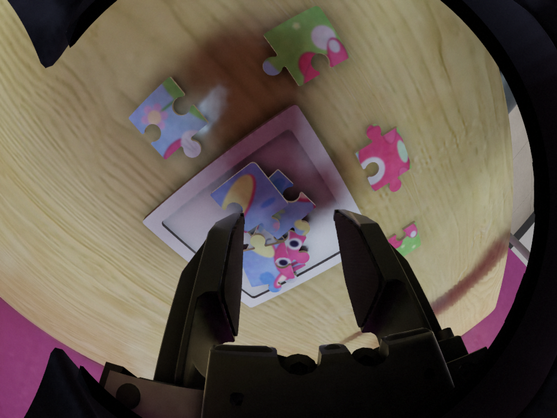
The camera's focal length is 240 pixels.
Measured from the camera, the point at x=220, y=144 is 117 mm away.
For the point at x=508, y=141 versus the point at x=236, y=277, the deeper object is the point at x=508, y=141.
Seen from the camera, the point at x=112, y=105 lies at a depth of 95 mm.
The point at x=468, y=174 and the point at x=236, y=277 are 182 mm apart.
